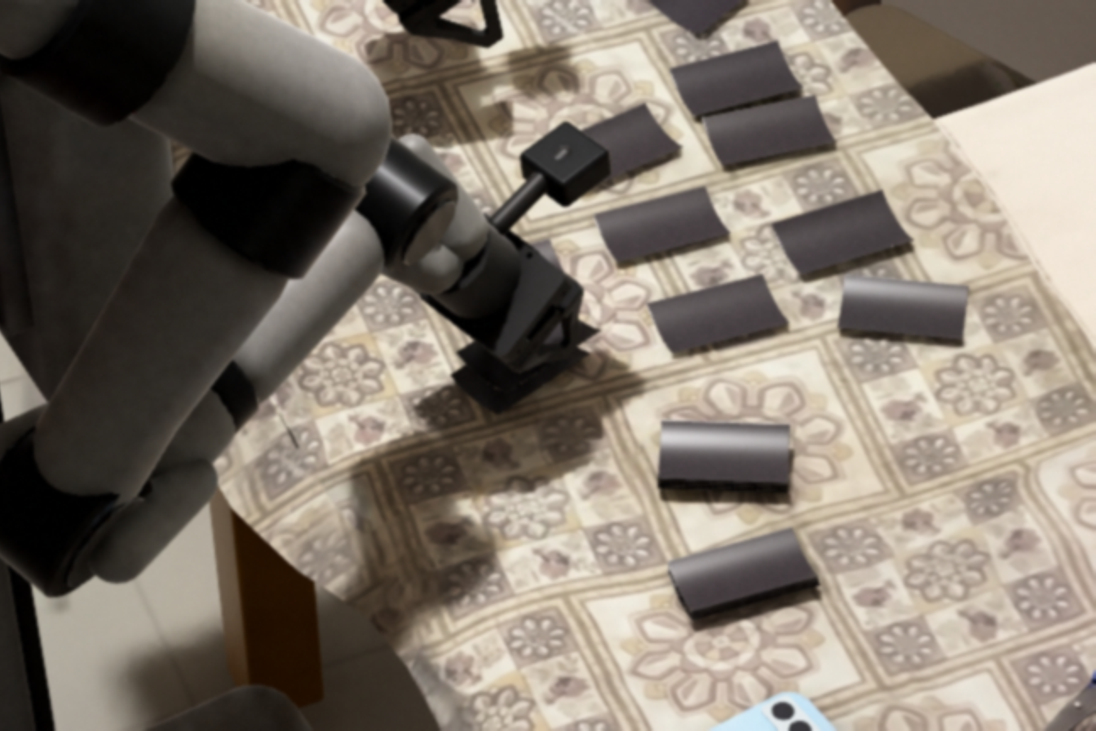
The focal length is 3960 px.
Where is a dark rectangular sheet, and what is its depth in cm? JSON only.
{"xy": [934, 305], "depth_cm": 259.4}
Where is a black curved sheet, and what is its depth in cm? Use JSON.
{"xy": [719, 87], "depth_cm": 273.9}
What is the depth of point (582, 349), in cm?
257.6
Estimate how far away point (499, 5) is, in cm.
279.2
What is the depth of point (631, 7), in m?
2.790
